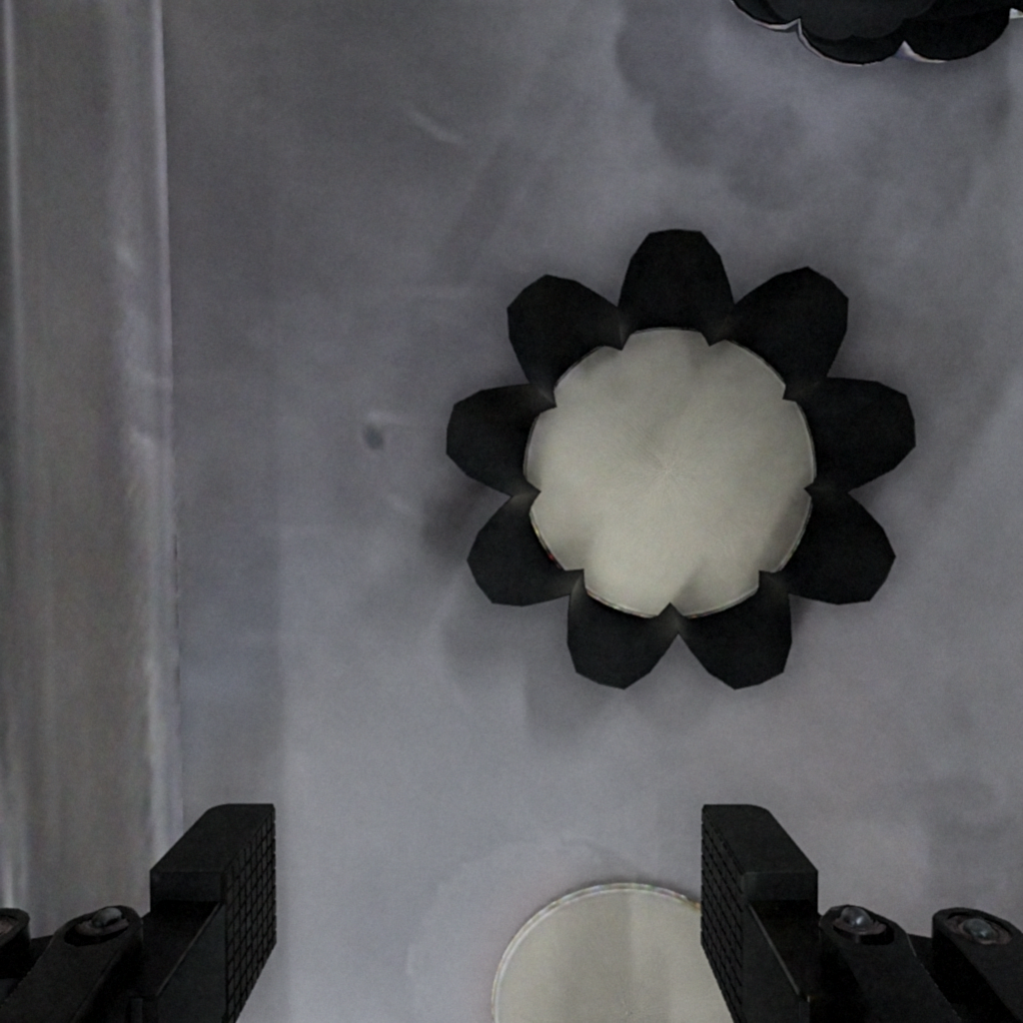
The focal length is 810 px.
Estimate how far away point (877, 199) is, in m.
0.135
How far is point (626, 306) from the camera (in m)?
0.123
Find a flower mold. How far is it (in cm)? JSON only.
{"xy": [813, 315], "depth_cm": 12.0}
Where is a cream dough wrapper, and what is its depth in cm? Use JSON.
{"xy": [709, 463], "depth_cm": 12.8}
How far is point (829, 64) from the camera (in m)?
0.135
